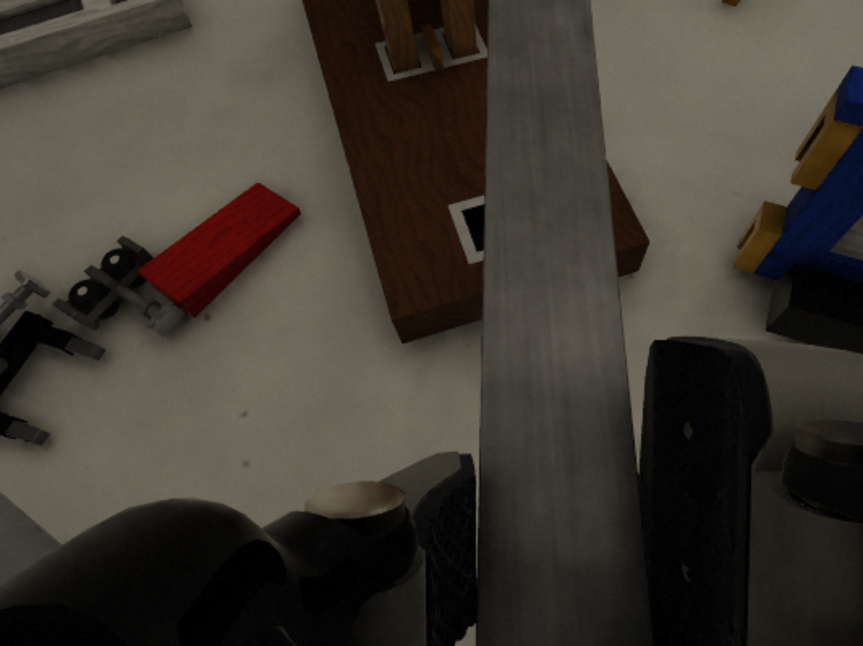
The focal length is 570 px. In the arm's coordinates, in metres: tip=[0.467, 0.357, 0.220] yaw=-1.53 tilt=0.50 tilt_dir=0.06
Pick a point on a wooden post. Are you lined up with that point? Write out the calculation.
Wooden post: at (400, 21)
Spot straight below the gripper: (532, 546)
Offset right in the picture ≈ -0.055 m
Offset up in the picture ≈ 0.216 m
Picture right, in the arm's axes = (cos(yaw), sin(yaw)) = (cos(-1.53), sin(-1.53)) = (0.041, -0.999)
Picture up, in the arm's axes = (-sin(yaw), cos(yaw)) = (0.999, 0.041)
Move = offset right · picture right + offset up · picture up = -0.055 · (0.041, -0.999) + 0.216 · (0.999, 0.041) = (0.214, 0.064) m
New position = tip + move = (0.467, 0.357) + (0.214, 0.064) = (0.681, 0.421) m
Distance to move = √(0.214² + 0.064²) = 0.223 m
Lined up (within 0.02 m)? 0.223 ≥ 0.02, so no
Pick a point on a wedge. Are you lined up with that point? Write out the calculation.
Wedge: at (191, 271)
Spot straight below the gripper: (532, 546)
Offset right in the picture ≈ -0.146 m
Offset up in the picture ≈ 0.111 m
Picture right, in the arm's axes = (cos(yaw), sin(yaw)) = (cos(-1.53), sin(-1.53)) = (0.041, -0.999)
Picture up, in the arm's axes = (-sin(yaw), cos(yaw)) = (0.999, 0.041)
Move = offset right · picture right + offset up · picture up = -0.146 · (0.041, -0.999) + 0.111 · (0.999, 0.041) = (0.105, 0.150) m
New position = tip + move = (0.467, 0.357) + (0.105, 0.150) = (0.572, 0.507) m
Distance to move = √(0.105² + 0.150²) = 0.183 m
Lined up (within 0.02 m)? 0.183 ≥ 0.02, so no
